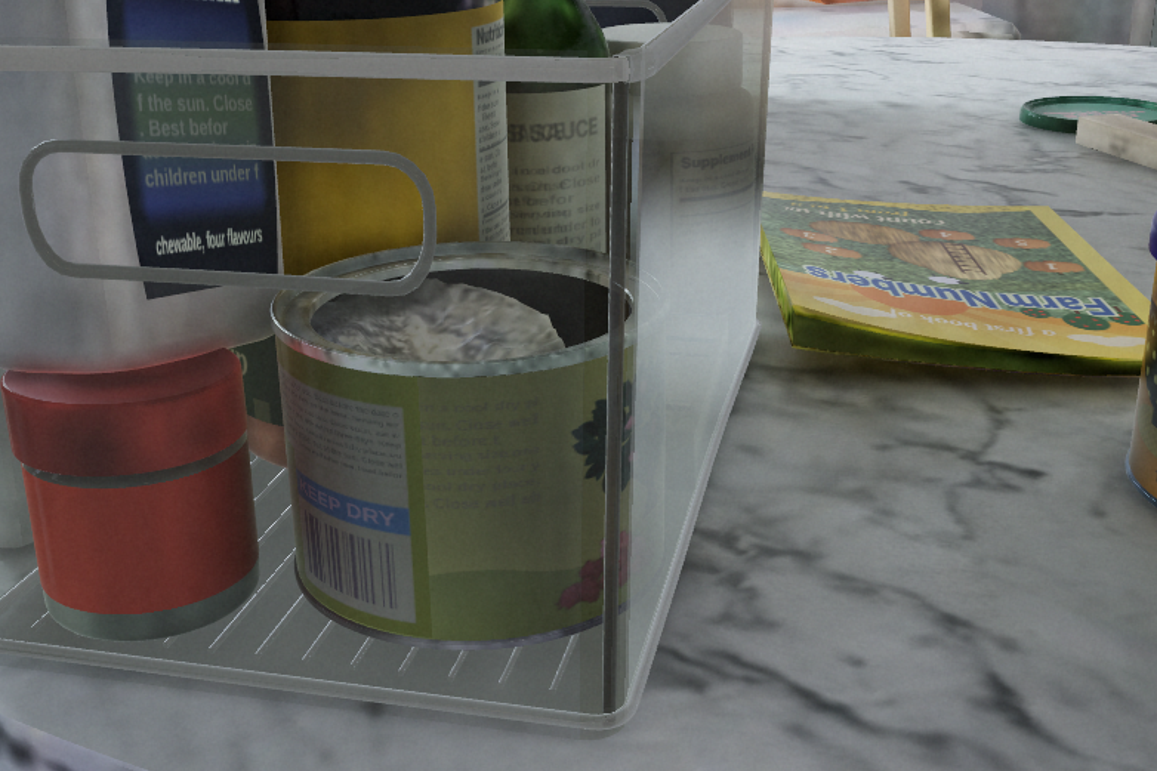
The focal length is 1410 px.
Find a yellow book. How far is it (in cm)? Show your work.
Position in the image: (943, 275)
Edge pixels: (767, 276), (1143, 295)
Size in pixels = sqrt((1143 - 767)**2 + (295 - 276)**2) = 376 px
Real size ~ 13.2 cm
Distance from the camera = focal length * real size / size in pixels = 1410 * 13.2 / 376 = 49.5 cm
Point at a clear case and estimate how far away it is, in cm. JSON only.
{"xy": [283, 443], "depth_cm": 25.8}
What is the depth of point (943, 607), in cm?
31.1
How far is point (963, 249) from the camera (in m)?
0.541
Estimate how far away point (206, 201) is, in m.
0.295
